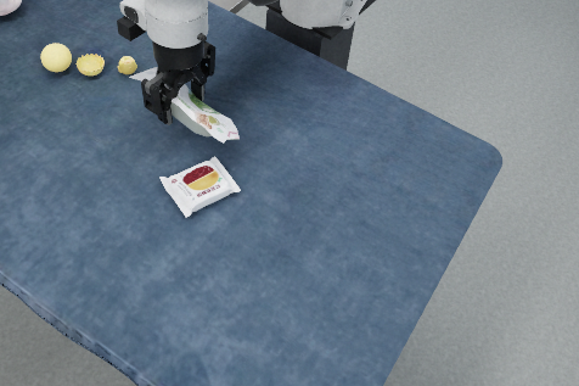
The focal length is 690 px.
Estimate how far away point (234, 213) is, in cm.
107.9
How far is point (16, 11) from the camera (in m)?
1.338
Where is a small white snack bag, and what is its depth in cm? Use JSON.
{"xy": [208, 178], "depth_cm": 109.1}
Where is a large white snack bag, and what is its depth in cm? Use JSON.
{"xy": [202, 117], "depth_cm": 106.7}
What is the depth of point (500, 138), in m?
2.372
